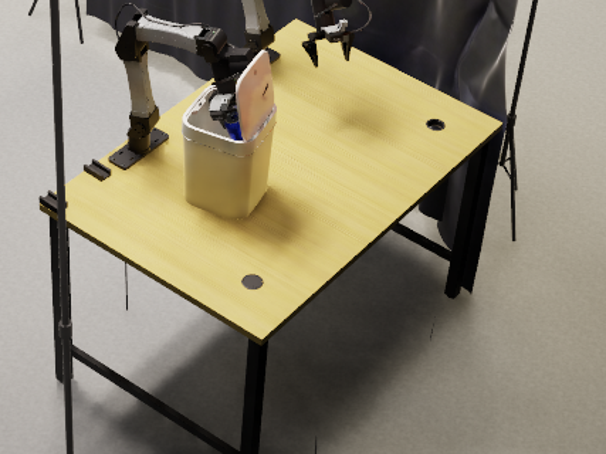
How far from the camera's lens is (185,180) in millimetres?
4605

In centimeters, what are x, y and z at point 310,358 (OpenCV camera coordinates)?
(2.3, 41.9, 525.6)

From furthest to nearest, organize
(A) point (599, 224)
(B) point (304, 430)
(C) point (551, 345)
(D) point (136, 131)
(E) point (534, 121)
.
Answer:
(E) point (534, 121)
(A) point (599, 224)
(C) point (551, 345)
(B) point (304, 430)
(D) point (136, 131)

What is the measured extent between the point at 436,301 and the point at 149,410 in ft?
3.48

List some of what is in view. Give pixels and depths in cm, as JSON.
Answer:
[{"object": "white garbage bin", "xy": [227, 165], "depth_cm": 447.6}]

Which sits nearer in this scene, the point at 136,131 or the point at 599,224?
the point at 136,131

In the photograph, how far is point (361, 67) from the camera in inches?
203.87

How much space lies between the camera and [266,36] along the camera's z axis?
16.469 feet

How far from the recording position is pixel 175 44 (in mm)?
4466

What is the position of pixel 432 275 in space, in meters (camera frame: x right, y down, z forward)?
(0.437, 0.166, 5.576)

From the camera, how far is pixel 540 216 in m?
5.84

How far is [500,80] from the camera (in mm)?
4952

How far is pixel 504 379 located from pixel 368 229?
0.91m

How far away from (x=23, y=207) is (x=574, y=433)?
2.02m

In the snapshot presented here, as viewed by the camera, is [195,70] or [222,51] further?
[195,70]

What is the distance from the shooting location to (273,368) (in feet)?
17.10

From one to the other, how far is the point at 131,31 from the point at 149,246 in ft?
1.92

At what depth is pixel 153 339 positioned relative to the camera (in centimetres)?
526.6
